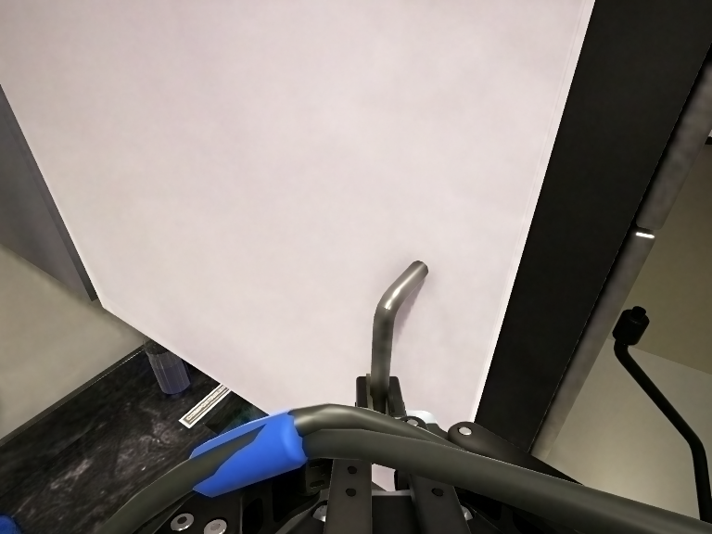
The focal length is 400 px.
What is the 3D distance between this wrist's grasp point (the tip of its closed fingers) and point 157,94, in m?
0.191

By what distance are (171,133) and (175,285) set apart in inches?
5.09

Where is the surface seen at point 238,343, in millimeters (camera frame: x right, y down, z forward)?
(-87, 56, 294)

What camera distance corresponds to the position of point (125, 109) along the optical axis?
230mm

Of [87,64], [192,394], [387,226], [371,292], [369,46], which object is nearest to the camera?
[369,46]

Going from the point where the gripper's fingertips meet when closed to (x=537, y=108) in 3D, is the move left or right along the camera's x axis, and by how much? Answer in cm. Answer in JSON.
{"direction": "right", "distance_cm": 4.2}

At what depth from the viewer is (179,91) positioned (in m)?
0.197

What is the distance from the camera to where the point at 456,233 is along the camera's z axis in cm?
14.9

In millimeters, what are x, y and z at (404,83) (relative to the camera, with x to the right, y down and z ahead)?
(16, -61, 133)

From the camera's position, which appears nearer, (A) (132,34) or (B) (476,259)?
(B) (476,259)

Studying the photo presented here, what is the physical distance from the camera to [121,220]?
0.995ft

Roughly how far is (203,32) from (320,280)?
12.2 cm

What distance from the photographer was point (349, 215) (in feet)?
0.571

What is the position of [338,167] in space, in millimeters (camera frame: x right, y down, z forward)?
(-7, -41, 165)

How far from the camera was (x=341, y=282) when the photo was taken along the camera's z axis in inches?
7.79

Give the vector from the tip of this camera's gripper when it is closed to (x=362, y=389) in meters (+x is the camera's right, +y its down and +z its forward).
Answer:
(-0.007, -0.008, -0.017)

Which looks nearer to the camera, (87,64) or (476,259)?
(476,259)

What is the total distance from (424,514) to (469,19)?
0.136 metres

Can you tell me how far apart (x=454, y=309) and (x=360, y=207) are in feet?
0.192

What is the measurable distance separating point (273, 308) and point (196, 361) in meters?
0.158

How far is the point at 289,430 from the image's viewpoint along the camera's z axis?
0.249ft

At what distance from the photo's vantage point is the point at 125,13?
0.191 metres

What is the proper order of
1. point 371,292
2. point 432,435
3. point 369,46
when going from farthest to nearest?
point 371,292 → point 369,46 → point 432,435

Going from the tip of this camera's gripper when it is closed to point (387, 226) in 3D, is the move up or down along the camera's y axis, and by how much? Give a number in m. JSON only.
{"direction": "up", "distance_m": 0.080}

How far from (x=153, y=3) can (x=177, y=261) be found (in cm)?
16.1

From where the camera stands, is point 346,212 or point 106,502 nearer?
point 346,212

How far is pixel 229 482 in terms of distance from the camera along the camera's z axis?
0.079 metres
